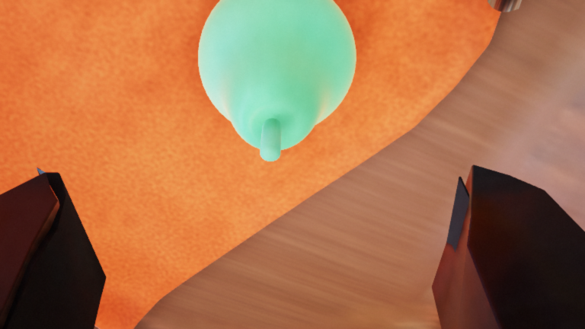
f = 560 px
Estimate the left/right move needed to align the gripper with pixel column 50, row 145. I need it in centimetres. left 7.5 cm
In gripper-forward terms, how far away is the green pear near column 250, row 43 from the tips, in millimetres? about 55 mm
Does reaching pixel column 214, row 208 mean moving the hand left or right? left
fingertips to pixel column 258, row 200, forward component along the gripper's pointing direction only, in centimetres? about 9.0 cm
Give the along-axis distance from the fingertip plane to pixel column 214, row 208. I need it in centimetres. about 9.1 cm
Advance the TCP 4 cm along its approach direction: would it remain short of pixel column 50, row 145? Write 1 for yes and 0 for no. 1
